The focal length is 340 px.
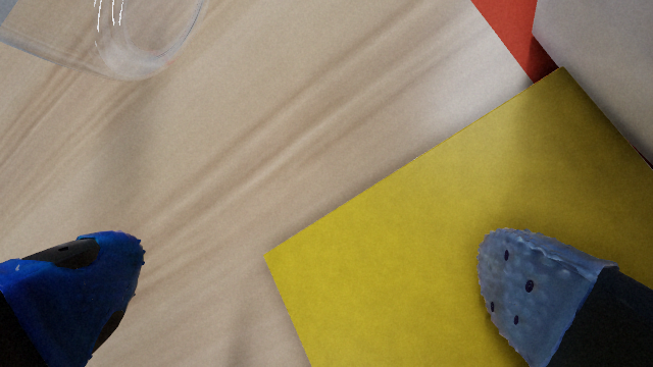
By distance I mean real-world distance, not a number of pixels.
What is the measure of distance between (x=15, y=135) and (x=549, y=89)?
0.307 m

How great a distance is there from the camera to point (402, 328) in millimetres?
106

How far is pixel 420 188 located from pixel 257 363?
95 millimetres

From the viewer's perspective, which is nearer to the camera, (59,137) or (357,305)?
(357,305)

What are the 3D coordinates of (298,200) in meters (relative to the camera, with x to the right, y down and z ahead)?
(-0.011, 0.007, 0.133)

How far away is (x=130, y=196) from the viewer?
17.7 cm

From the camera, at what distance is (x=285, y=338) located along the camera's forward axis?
131 millimetres

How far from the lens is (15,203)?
0.743 ft

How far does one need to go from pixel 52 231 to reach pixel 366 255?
20.1 centimetres

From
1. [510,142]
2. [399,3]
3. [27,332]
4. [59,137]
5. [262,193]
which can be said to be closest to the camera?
[27,332]

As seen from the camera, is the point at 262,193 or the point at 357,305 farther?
the point at 262,193

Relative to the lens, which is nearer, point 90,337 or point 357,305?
point 90,337

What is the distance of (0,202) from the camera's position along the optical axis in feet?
0.773

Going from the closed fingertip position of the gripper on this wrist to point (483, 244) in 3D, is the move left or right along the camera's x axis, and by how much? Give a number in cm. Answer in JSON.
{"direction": "right", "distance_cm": 4.6}

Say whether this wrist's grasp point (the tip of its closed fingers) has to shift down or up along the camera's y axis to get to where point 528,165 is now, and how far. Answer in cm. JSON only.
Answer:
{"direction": "up", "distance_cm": 1.8}

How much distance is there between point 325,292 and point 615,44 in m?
0.100

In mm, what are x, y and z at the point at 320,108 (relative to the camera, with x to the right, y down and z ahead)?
(-2, -29, 131)

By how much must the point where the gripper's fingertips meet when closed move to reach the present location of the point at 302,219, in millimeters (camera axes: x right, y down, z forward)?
(-4, 1, 36)

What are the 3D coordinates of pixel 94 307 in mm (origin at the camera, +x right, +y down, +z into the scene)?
(-52, 28, 76)

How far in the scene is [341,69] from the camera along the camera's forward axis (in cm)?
12.9

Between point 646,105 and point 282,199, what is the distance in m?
0.109

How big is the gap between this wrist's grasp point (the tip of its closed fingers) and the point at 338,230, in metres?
0.024

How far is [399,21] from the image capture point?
4.72 inches

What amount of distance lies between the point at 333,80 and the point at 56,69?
0.643ft

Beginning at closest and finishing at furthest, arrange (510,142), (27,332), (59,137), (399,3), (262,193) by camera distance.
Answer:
(27,332) < (510,142) < (399,3) < (262,193) < (59,137)

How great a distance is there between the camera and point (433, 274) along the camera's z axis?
0.103 meters

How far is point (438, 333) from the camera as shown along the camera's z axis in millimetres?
102
